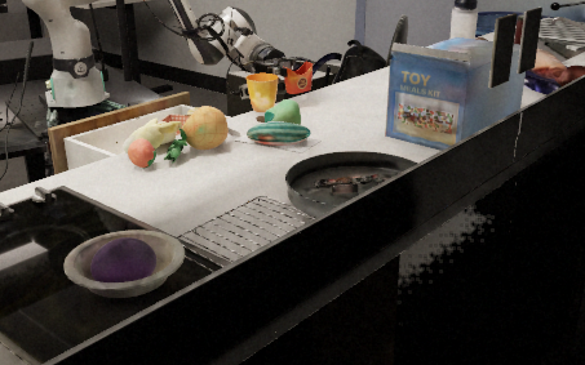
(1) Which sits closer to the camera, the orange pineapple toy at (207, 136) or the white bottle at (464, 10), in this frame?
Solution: The orange pineapple toy.
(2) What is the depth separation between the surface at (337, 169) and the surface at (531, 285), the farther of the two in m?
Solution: 0.43 m.
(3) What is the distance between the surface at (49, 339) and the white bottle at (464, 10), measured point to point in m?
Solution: 1.64 m.
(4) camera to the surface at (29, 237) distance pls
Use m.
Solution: 1.04 m.
